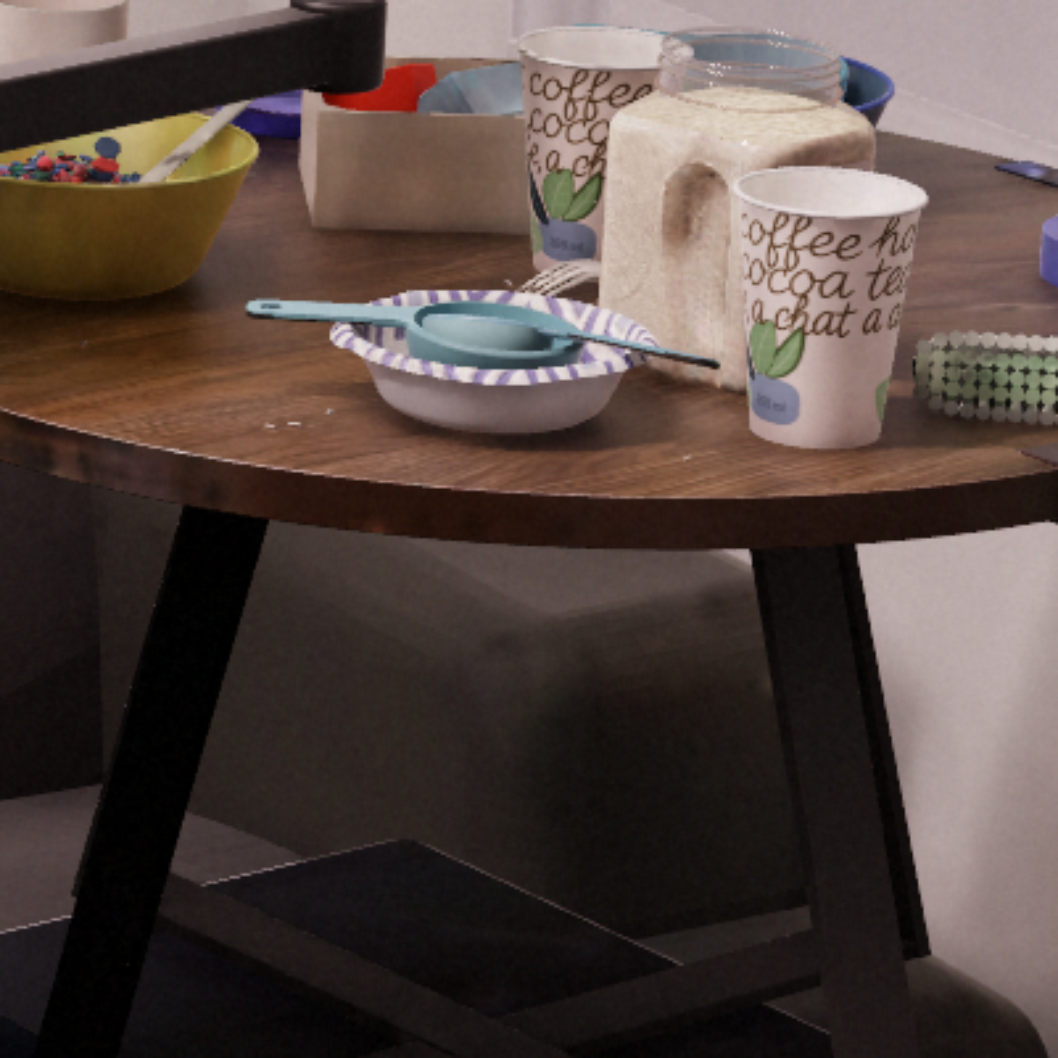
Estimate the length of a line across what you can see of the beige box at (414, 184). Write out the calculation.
Real span ≈ 6.1 cm
Edge pixels: (413, 231), (416, 113)
Span in the image = √((416 − 413)² + (231 − 113)²) = 118 px
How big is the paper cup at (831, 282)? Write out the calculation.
Real span ≈ 13.4 cm
Edge pixels: (831, 169), (831, 448)
Span in the image = 448 − 169 = 279 px
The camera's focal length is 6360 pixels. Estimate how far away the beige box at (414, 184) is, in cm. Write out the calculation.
Distance = focal length × real span ÷ span in the image = 6360 × 6.1 ÷ 118 = 328.8 cm
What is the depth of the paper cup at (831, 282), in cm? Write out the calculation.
Distance = focal length × real span ÷ span in the image = 6360 × 13.4 ÷ 279 = 305.5 cm
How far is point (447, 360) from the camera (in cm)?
288.7
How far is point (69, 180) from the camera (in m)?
3.145
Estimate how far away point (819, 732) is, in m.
3.042
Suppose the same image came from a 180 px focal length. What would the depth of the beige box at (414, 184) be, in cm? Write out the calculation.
Distance = focal length × real span ÷ span in the image = 180 × 6.1 ÷ 118 = 9.3 cm
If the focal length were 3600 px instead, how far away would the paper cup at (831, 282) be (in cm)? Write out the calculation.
Distance = focal length × real span ÷ span in the image = 3600 × 13.4 ÷ 279 = 172.9 cm
